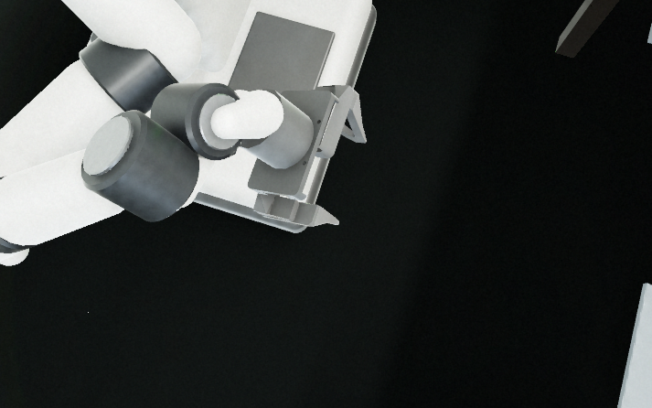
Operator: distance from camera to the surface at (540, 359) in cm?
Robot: ~104.9 centimetres
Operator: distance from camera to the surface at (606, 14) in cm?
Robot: ~103.9 centimetres
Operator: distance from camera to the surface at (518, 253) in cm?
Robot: ~109.8 centimetres
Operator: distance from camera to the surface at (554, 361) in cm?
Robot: ~104.7 centimetres
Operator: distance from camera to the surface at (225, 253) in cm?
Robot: ~111.6 centimetres
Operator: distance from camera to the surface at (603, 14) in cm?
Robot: ~104.2 centimetres
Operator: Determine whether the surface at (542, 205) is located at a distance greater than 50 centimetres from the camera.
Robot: yes
